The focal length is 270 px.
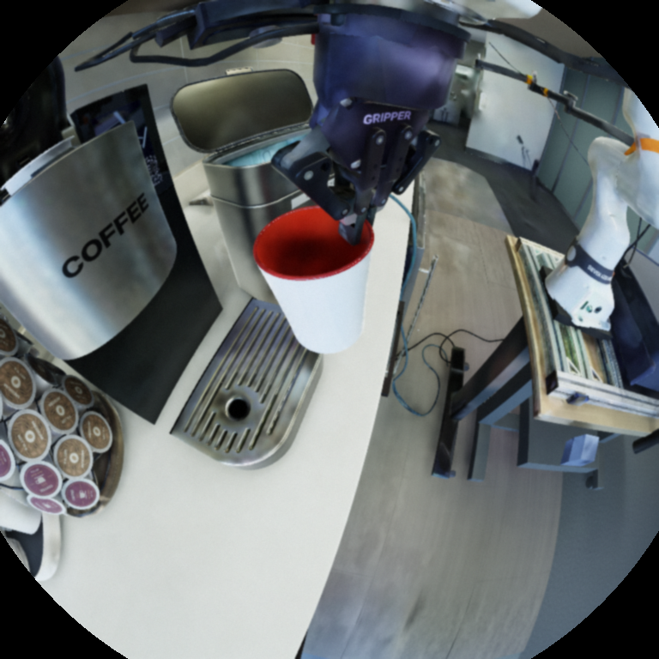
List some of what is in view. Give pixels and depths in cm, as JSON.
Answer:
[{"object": "coffee pod", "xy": [68, 417], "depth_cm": 17.0}, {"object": "drip tray", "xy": [226, 406], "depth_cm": 25.6}, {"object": "white red mug", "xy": [338, 285], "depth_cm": 17.2}]

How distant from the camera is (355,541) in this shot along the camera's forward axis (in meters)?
0.819

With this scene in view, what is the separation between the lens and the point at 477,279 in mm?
1689

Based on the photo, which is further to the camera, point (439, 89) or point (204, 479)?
point (204, 479)

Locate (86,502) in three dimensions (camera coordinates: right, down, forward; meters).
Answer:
(-0.280, 0.199, 0.166)

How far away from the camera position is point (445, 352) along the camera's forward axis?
4.393 feet

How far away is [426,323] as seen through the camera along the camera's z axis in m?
1.457

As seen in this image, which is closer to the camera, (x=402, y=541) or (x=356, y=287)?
(x=356, y=287)

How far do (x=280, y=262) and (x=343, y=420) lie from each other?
0.183 metres

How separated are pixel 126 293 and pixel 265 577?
0.927ft

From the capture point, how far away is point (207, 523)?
213 mm

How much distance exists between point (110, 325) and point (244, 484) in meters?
0.221

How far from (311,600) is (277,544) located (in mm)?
74

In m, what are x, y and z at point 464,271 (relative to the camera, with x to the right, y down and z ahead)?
(0.982, -0.421, 1.734)

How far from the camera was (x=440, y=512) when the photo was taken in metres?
0.866

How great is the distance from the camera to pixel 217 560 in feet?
0.616

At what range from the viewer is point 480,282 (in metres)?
1.669

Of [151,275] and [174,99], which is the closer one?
[151,275]
